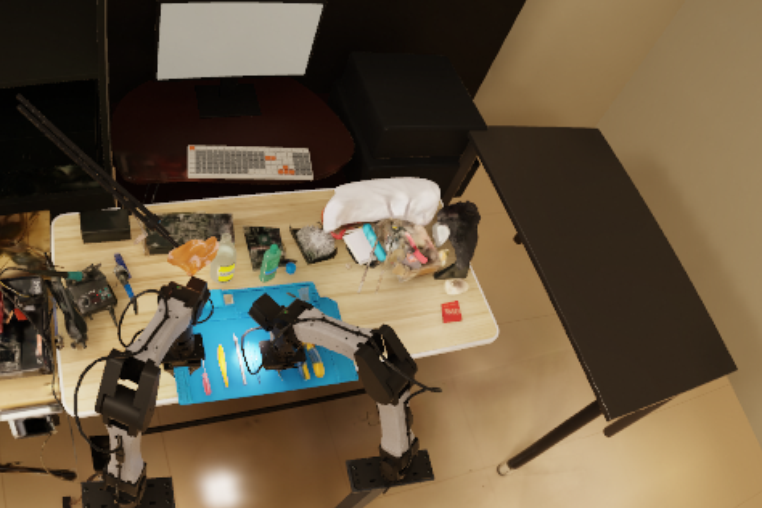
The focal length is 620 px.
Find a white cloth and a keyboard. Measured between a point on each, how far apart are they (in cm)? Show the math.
White cloth: at (356, 204), depth ≈ 176.5 cm
Keyboard: at (216, 164), depth ≈ 187.0 cm
Gap across the image ≈ 48.0 cm
Depth gap = 187.0 − 176.5 = 10.5 cm
Straight-line distance = √(gap across the image² + depth gap²) = √(48.0² + 10.5²) = 49.1 cm
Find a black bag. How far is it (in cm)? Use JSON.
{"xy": [462, 241], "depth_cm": 186.5}
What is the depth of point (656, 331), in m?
1.951
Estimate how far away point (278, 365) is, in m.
1.382
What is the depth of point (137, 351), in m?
0.936
